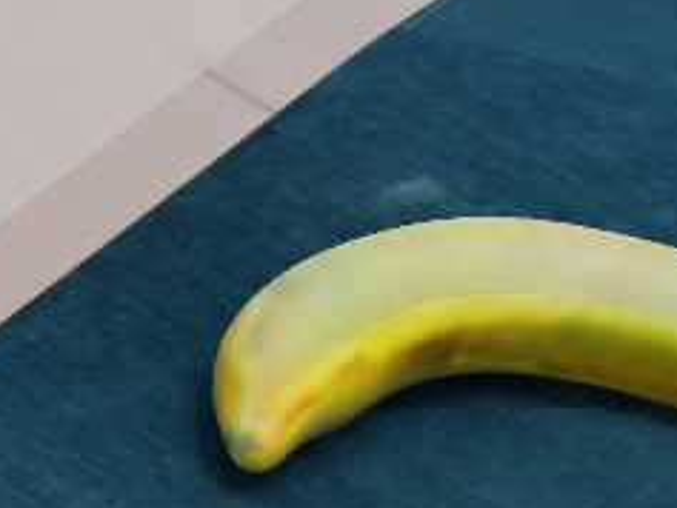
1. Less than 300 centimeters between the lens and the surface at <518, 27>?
yes
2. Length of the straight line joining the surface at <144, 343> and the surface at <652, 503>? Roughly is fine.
Roughly 12 centimeters in a straight line.
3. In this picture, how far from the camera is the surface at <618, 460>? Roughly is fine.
It's roughly 108 centimeters from the lens.
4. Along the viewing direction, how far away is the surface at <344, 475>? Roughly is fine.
About 106 centimeters from the camera.
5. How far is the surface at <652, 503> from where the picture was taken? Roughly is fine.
Roughly 107 centimeters from the viewpoint.
